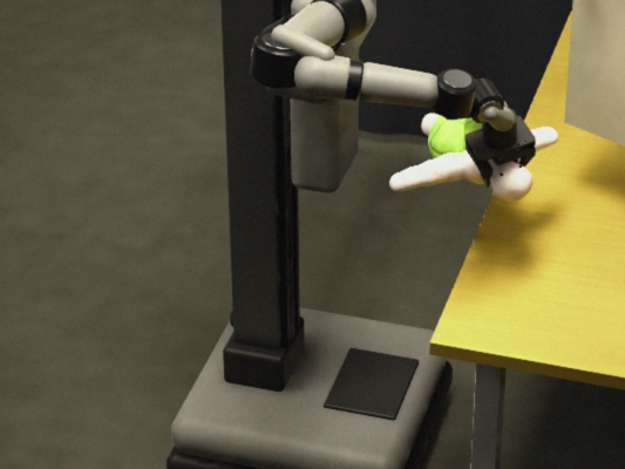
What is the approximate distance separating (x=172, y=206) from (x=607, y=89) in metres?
1.742

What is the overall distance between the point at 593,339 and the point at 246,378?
99.7cm

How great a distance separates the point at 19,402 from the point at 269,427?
0.665 m

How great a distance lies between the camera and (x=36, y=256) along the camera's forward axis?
4.664 m

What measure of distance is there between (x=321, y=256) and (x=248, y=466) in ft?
2.969

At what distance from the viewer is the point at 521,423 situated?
412.9 centimetres

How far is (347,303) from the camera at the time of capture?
14.749 ft

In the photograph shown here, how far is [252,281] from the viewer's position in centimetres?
382.0

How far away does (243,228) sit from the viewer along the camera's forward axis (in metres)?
3.753

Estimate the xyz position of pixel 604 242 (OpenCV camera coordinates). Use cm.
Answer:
(50.8, 1.3, 336.0)

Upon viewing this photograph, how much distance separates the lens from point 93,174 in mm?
4970

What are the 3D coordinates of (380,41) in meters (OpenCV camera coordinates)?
(0.173, -0.492, 4.922)

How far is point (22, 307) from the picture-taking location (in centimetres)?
449.0

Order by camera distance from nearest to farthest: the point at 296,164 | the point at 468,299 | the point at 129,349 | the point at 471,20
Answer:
the point at 468,299 → the point at 296,164 → the point at 129,349 → the point at 471,20

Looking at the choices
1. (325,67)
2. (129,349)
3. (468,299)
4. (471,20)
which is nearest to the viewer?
(325,67)

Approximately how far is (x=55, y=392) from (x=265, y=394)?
56.4 cm

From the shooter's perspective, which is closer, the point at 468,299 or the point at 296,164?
the point at 468,299

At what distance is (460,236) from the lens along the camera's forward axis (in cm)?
472.1

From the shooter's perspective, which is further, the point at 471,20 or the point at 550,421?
the point at 471,20

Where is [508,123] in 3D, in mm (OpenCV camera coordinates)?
(315, -178, 3110)

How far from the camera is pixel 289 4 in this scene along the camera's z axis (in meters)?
3.538

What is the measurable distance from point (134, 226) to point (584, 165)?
1530 millimetres

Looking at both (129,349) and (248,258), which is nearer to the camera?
(248,258)
